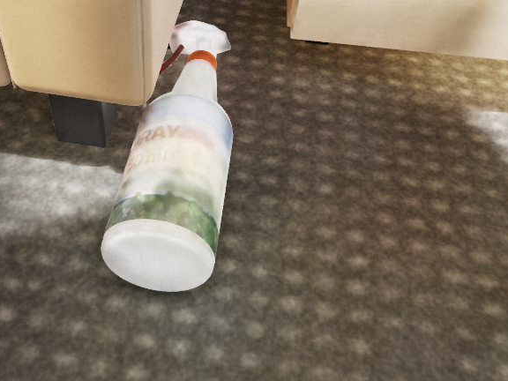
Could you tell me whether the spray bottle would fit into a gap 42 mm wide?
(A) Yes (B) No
(B) No
